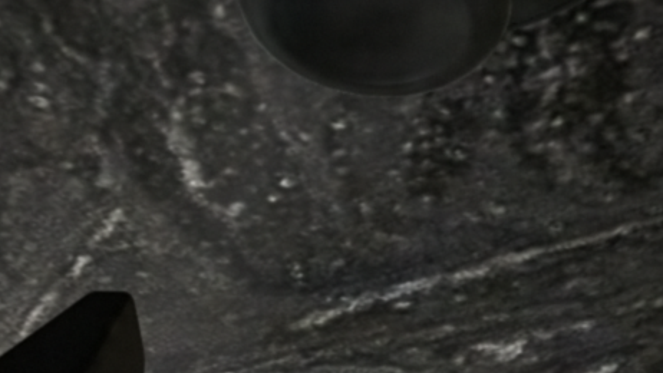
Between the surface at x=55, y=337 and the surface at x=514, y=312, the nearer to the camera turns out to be the surface at x=55, y=337.
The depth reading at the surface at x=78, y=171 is 24.9 cm.
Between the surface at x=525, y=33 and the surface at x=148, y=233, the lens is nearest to the surface at x=525, y=33.
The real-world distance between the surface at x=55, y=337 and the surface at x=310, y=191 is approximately 14.9 cm.
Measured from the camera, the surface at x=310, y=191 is 25.3 cm away.
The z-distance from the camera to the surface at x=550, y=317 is 29.0 cm.
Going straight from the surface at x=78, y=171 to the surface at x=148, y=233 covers 2.4 cm.
